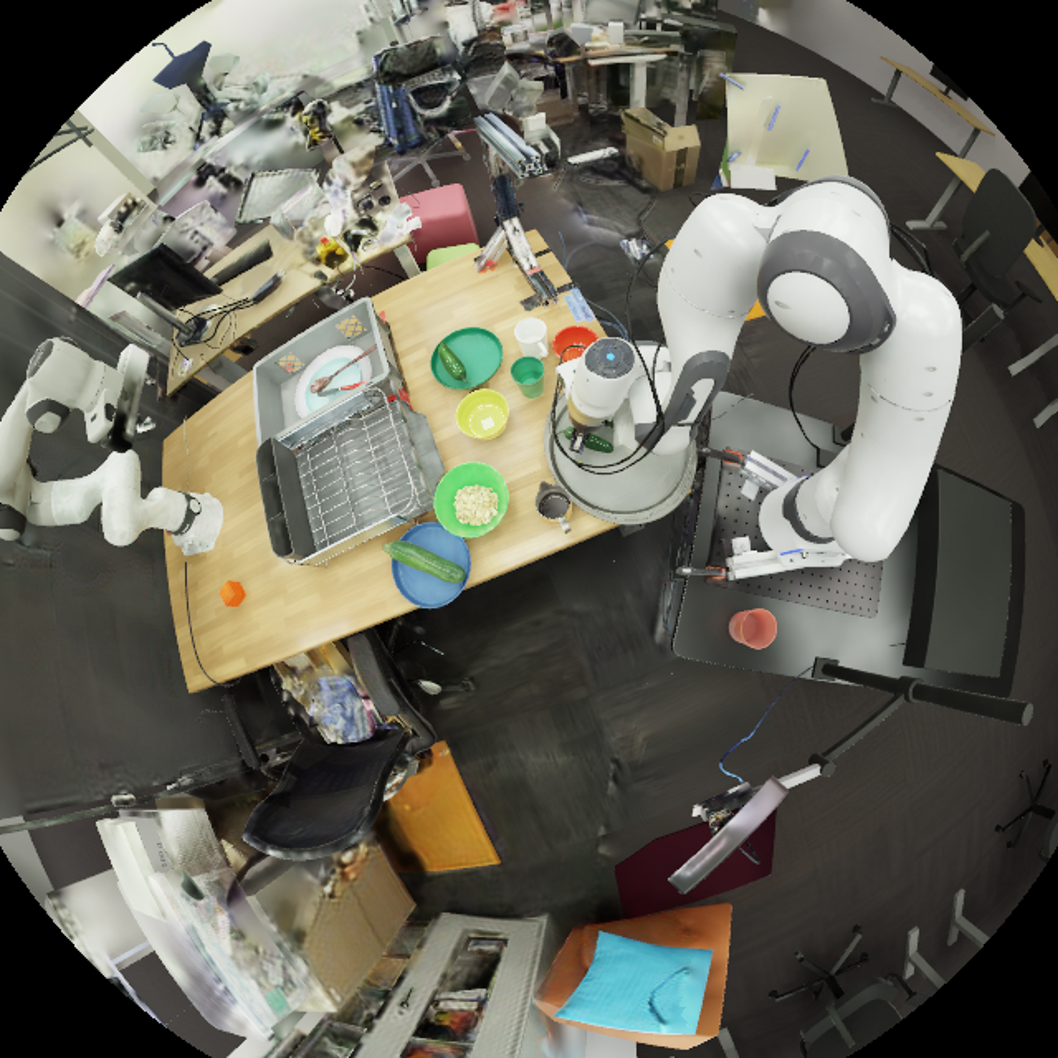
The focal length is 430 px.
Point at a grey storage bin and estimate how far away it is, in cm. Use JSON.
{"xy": [273, 377], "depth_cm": 103.3}
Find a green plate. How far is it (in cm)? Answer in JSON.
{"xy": [486, 344], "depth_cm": 99.2}
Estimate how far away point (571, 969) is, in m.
0.97
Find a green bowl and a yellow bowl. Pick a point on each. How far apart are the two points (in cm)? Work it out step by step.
Green bowl: pixel (490, 478), depth ≈ 89.9 cm
Yellow bowl: pixel (471, 417), depth ≈ 96.2 cm
Gap in the image plane ≈ 16.1 cm
Depth gap = 96.2 - 89.9 = 6.3 cm
Straight-line distance = √(gap in the image plane² + depth gap²) = √(16.1² + 6.3²) = 17.3 cm
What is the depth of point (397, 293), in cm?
107.5
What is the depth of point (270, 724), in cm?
128.3
